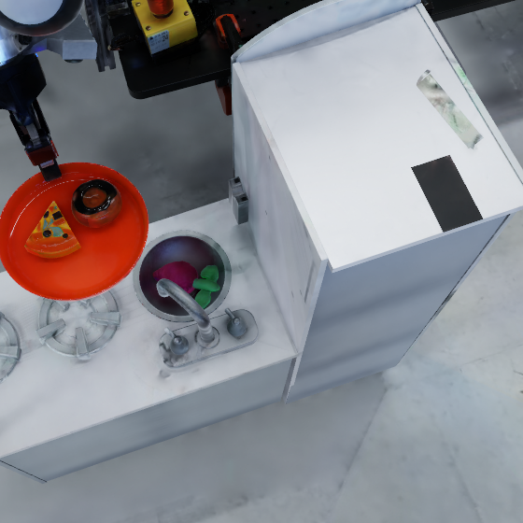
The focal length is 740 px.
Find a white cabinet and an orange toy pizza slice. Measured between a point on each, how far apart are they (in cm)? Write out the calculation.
White cabinet: at (330, 17), depth ≈ 91.1 cm
Orange toy pizza slice: at (49, 234), depth ≈ 88.2 cm
Gap in the image plane ≈ 43.3 cm
Depth gap = 91.1 − 88.2 = 2.9 cm
Distance = √(gap in the image plane² + depth gap²) = √(43.3² + 2.9²) = 43.4 cm
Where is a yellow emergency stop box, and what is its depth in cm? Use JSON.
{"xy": [176, 24], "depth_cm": 102.8}
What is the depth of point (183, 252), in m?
1.277
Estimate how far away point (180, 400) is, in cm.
121.9
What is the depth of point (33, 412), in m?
1.163
